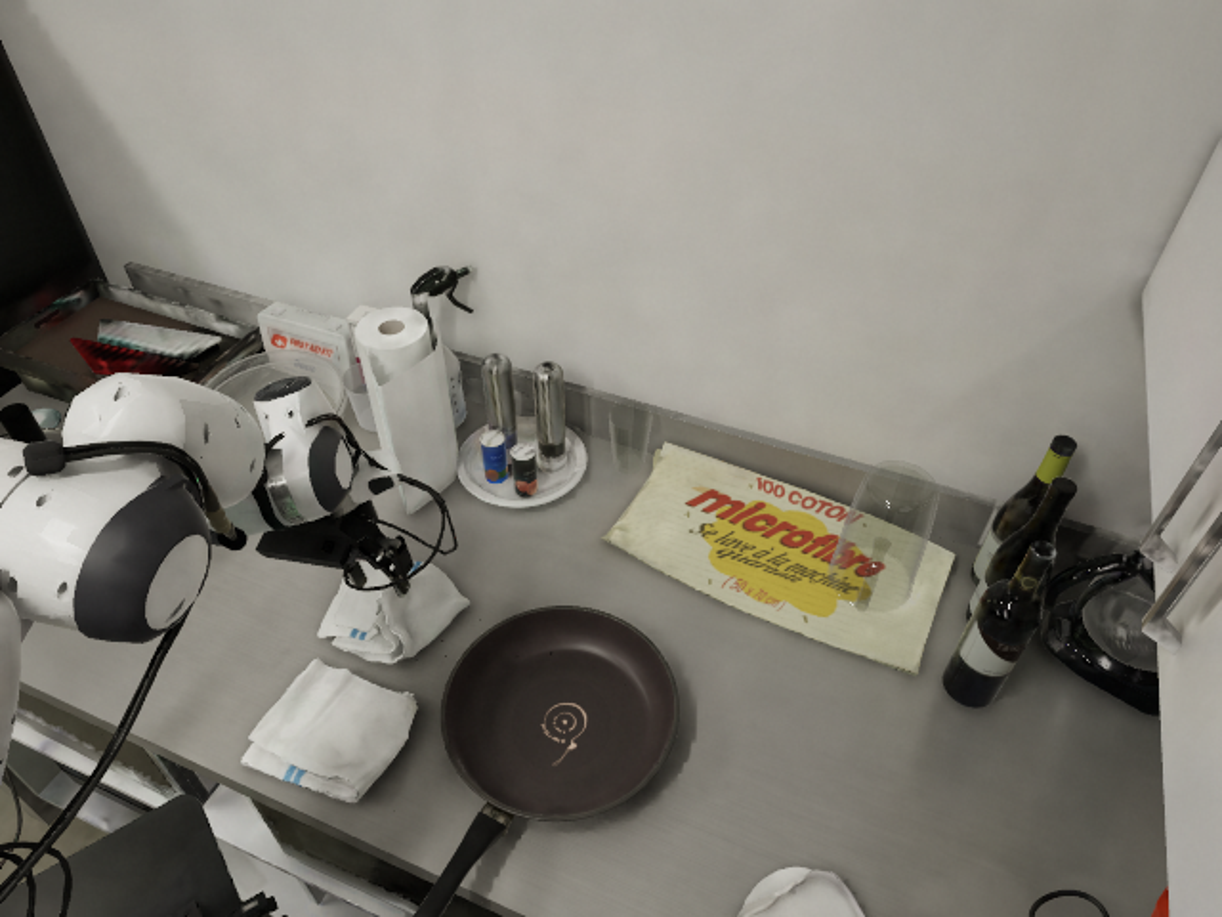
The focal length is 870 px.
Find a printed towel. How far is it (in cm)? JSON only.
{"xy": [779, 537], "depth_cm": 141.9}
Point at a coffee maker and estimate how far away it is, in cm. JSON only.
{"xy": [1074, 652], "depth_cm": 123.0}
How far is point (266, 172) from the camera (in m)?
1.517
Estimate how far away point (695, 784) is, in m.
1.124
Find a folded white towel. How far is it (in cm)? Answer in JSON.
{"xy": [335, 757], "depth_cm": 112.4}
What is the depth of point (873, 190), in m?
1.120
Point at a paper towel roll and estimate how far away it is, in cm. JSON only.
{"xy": [394, 362], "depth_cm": 134.3}
